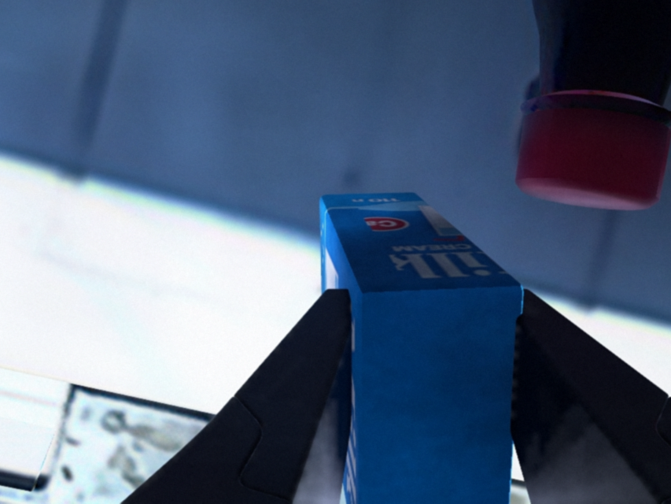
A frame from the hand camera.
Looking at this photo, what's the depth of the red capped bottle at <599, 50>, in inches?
5.5

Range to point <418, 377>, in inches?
4.0

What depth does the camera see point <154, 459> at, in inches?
9.2

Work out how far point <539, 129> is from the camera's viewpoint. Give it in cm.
14.5

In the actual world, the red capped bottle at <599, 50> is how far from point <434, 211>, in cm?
4.6

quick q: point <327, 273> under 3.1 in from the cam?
No

